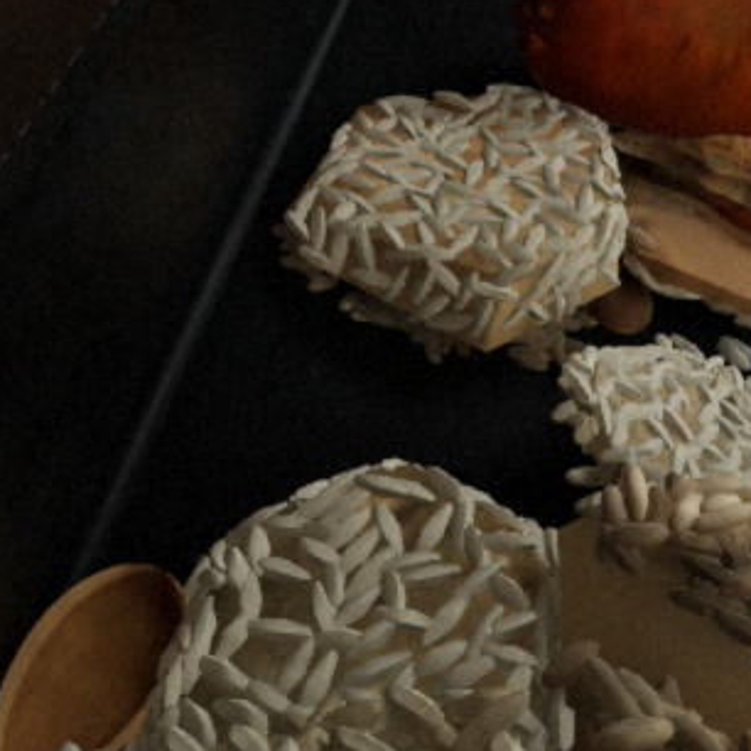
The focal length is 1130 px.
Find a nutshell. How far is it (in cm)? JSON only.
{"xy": [74, 685], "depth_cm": 9.9}
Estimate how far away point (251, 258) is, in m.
0.137
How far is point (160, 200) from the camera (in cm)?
11.1
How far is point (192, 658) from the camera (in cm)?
9.7
